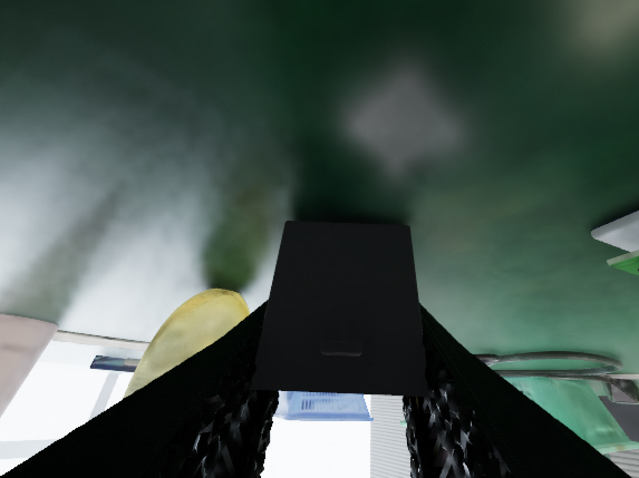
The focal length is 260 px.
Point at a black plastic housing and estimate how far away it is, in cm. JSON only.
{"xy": [312, 321], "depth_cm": 6.4}
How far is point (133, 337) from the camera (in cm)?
31.7
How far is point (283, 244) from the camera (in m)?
0.08
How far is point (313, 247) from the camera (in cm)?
7.5
